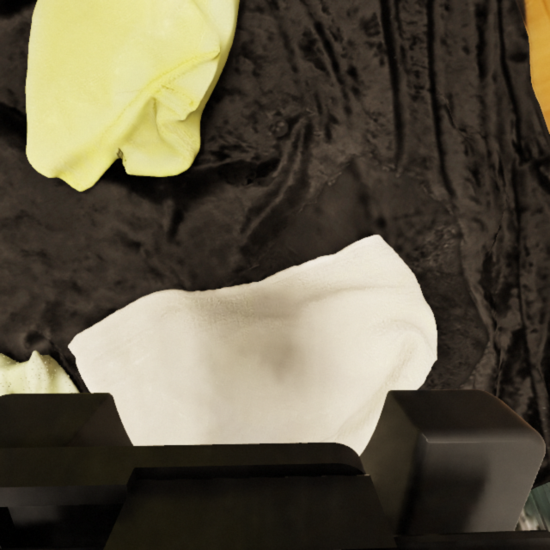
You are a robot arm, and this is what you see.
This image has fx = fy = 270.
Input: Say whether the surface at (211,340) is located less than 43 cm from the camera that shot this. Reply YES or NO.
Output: YES
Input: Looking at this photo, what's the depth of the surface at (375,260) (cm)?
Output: 21.3
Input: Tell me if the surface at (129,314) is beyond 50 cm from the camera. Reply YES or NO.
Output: NO
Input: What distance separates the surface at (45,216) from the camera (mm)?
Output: 210
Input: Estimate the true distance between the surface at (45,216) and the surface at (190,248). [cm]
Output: 11.1
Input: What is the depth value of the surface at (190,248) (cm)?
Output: 21.7
